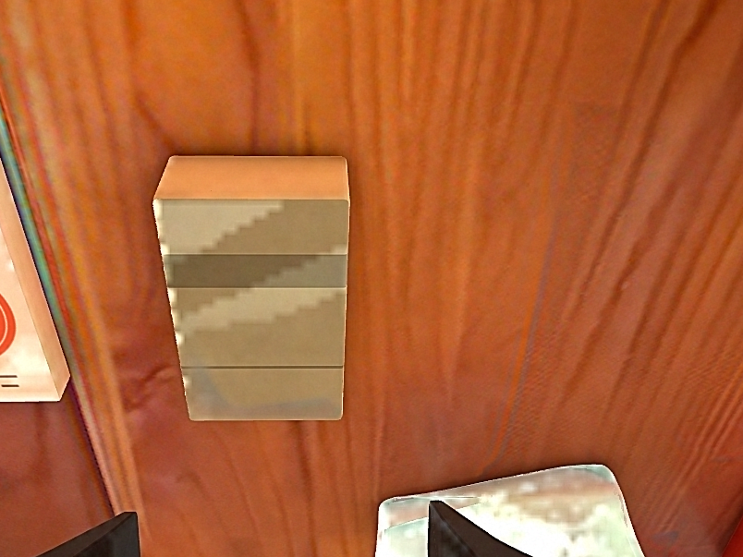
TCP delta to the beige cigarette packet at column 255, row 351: left: 1.2cm; up: 2.1cm; forward: 5.8cm
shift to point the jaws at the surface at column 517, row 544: right: 8.4cm; down: 7.2cm
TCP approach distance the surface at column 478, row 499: 11.3cm
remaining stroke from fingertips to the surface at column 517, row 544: 9.1cm
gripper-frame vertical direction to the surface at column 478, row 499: down
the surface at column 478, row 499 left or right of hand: right
